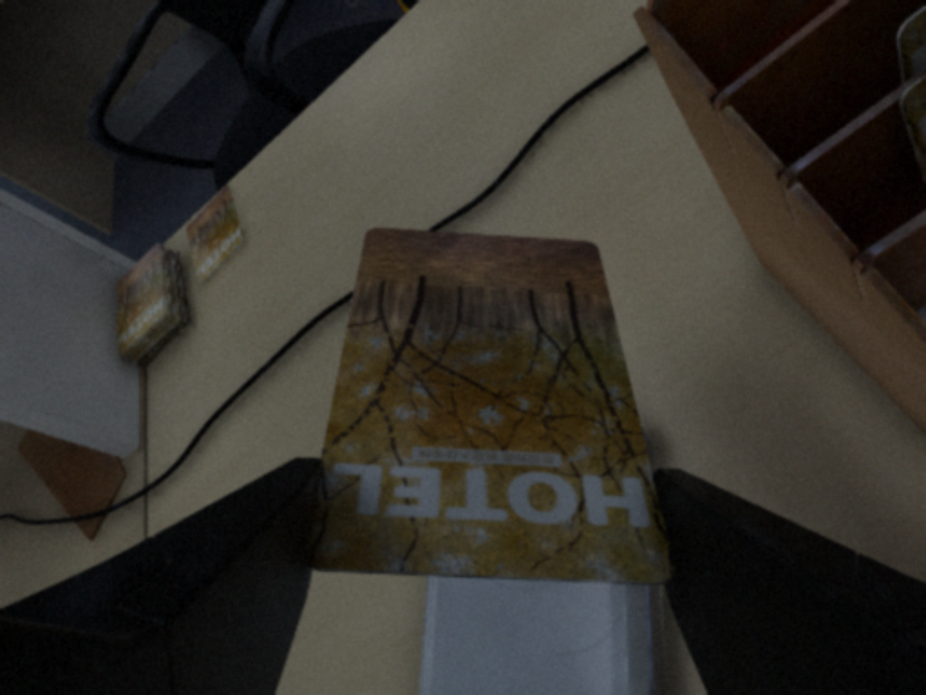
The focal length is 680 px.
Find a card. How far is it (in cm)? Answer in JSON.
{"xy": [523, 341], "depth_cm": 13.2}
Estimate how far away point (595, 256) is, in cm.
15.4
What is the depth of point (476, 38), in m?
0.45
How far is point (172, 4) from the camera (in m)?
1.10
